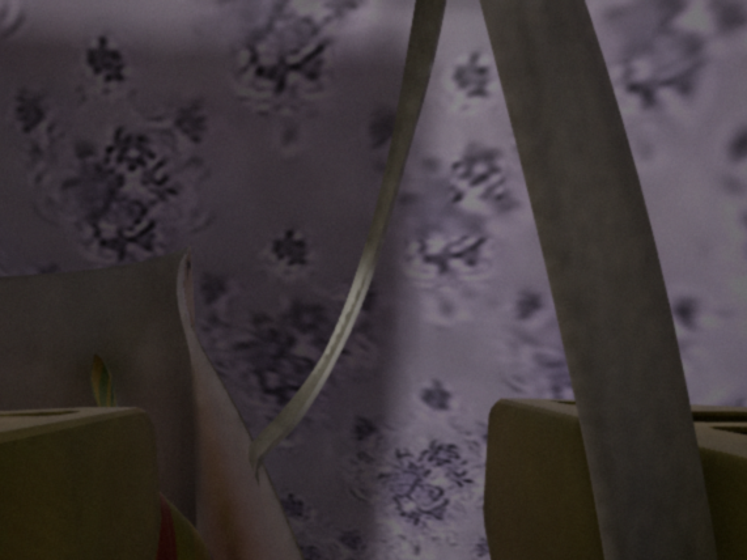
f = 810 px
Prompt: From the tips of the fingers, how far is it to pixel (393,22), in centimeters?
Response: 19.6 cm.

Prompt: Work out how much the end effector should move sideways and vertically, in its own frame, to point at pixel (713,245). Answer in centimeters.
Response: Right by 12.9 cm, down by 2.7 cm.

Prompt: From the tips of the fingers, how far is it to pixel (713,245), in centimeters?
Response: 24.3 cm.

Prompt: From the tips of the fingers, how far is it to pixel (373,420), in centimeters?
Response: 25.4 cm.

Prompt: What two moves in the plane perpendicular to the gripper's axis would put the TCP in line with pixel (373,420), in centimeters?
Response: Right by 1.3 cm, down by 10.6 cm.

